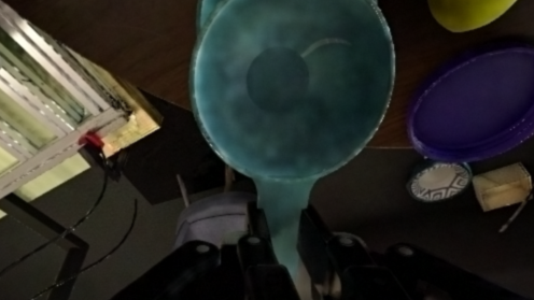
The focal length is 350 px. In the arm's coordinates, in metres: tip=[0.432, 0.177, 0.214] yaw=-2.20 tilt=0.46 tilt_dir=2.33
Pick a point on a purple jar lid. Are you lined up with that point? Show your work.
Purple jar lid: at (485, 120)
Going straight down, the gripper lands at: (272, 81)
Error right in the image ≈ 0.163 m
Error up in the image ≈ -0.020 m
Image right, in the arm's axes = (cos(yaw), sin(yaw)) = (cos(-2.20), sin(-2.20)) = (-0.589, -0.808)
Image up, in the arm's axes = (-sin(yaw), cos(yaw)) = (0.808, -0.589)
Move = error right * image right + error up * image up = 0.163 * (-0.589, -0.808) + (-0.020) * (0.808, -0.589) = (-0.112, -0.120) m
Target = tip + move = (0.432, 0.177) + (-0.112, -0.120) = (0.320, 0.057) m
Length of the move = sqrt((-0.112)^2 + (-0.120)^2) = 0.164 m
Lined up (within 0.02 m)? 0.164 >= 0.02, so no
